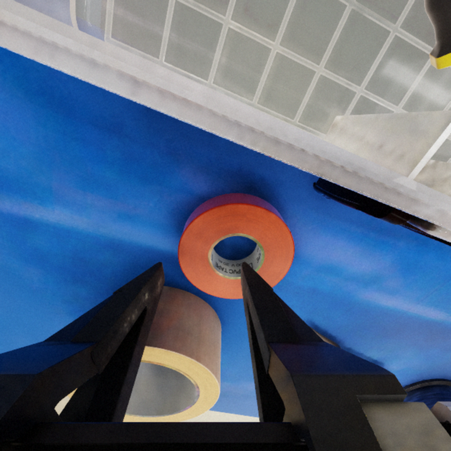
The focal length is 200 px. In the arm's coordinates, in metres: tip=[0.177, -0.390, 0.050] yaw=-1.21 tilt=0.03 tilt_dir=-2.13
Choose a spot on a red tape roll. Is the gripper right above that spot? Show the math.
Red tape roll: at (199, 232)
Where the gripper would land: (203, 263)
Gap right in the image ~ -0.001 m
Gap up in the image ~ 0.023 m
Image right, in the arm's axes = (cos(yaw), sin(yaw)) = (cos(-1.21), sin(-1.21)) = (0.353, -0.936)
Image up, in the arm's axes = (-sin(yaw), cos(yaw)) = (0.936, 0.353)
Move = gap right * image right + gap up * image up = -0.001 * (0.353, -0.936) + 0.023 * (0.936, 0.353) = (0.021, 0.009) m
Goal = tip + move = (0.177, -0.390) + (0.021, 0.009) = (0.198, -0.381) m
Distance to move = sqrt(0.021**2 + 0.009**2) = 0.023 m
Lined up (within 0.02 m)? 0.023 >= 0.02, so no
